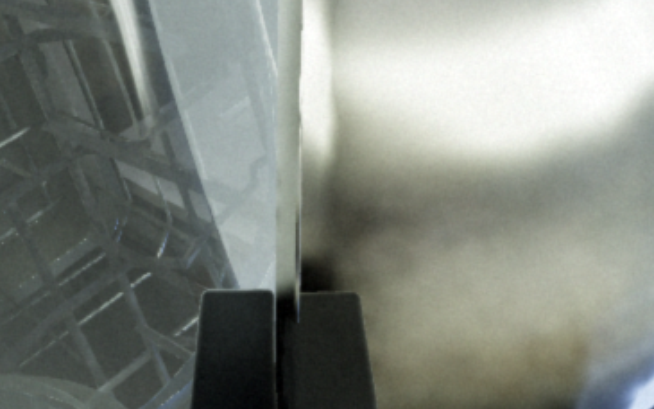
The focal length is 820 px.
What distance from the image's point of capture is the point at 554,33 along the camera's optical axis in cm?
8.7

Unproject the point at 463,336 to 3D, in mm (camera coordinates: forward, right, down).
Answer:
(94, 15, 15)

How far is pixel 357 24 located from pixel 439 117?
0.042 ft

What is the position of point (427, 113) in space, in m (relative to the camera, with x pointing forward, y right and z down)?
(0.084, 0.010, -0.009)

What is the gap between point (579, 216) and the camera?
93 millimetres

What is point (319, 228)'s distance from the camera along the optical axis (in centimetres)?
8.3

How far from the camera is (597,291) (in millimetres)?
98

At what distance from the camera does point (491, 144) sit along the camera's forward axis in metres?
0.087

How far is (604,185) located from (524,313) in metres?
0.017

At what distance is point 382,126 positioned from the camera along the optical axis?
83mm

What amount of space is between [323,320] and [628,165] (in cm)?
4.0

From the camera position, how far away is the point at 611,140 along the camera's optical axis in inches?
3.60

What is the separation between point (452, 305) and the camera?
0.301 feet

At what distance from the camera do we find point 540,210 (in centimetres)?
9.1

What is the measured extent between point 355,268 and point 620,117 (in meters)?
0.034

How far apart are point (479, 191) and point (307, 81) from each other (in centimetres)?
2.3

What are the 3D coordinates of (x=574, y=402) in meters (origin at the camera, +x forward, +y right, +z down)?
(0.108, 0.031, 0.025)
